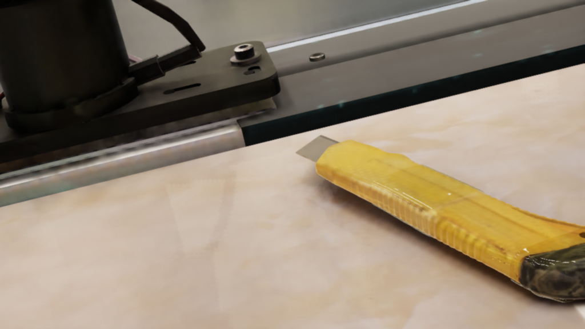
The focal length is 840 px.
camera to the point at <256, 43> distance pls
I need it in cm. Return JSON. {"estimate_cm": 45.5}
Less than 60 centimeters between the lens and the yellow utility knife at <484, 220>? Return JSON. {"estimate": true}
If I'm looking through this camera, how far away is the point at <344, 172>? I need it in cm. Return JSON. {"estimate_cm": 29.9}
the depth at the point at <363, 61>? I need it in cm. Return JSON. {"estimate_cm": 44.9}
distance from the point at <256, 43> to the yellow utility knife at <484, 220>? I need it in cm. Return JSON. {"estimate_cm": 23.3}
